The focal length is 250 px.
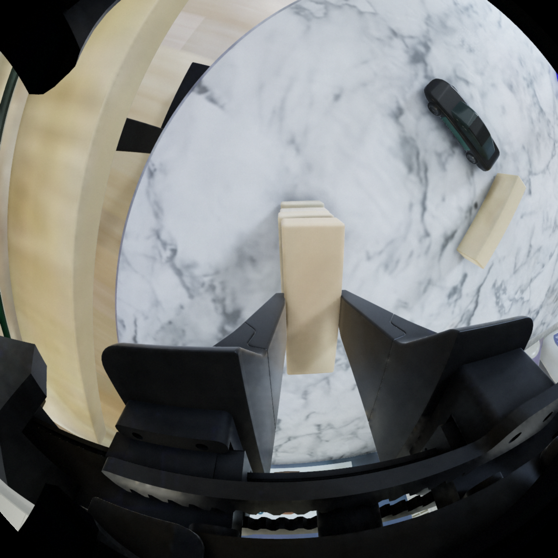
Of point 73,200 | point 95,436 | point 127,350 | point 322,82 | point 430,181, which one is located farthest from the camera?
point 95,436

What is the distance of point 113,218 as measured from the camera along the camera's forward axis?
0.847m

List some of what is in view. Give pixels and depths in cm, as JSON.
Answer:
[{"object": "wooden block", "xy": [315, 296], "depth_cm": 10.0}, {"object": "black toy car", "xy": [452, 117], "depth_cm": 10.8}]

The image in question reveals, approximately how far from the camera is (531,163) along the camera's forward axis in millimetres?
122

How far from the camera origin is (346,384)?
0.209 meters

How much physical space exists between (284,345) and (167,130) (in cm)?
14.4

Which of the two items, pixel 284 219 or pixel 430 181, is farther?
pixel 430 181

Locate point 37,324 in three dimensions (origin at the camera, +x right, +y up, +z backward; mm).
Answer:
(-176, -33, -120)

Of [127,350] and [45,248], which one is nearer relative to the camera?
[127,350]

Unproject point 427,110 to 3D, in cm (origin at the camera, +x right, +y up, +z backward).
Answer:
(9.9, 11.1, -11.9)

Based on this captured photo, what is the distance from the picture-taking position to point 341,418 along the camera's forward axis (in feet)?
0.757

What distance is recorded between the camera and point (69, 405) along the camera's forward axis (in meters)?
0.159

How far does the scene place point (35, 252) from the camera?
0.098 metres

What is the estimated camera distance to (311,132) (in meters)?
0.130

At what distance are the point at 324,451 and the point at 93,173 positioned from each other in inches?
13.90

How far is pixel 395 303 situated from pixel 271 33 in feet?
0.683

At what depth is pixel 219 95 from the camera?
0.120 meters

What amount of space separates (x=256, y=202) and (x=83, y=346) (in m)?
0.160
